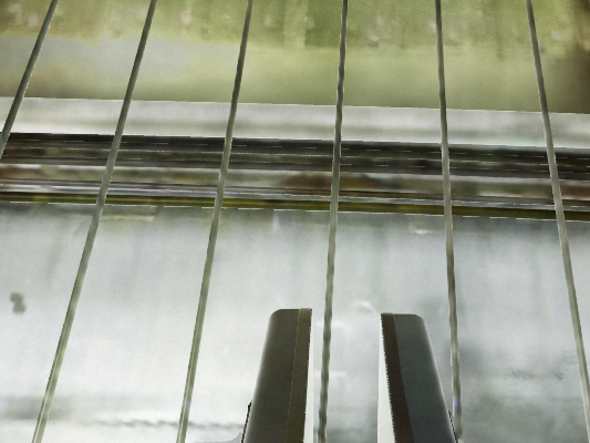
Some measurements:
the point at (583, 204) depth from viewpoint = 17.5cm
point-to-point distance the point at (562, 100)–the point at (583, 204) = 5.4cm
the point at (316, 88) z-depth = 21.4cm
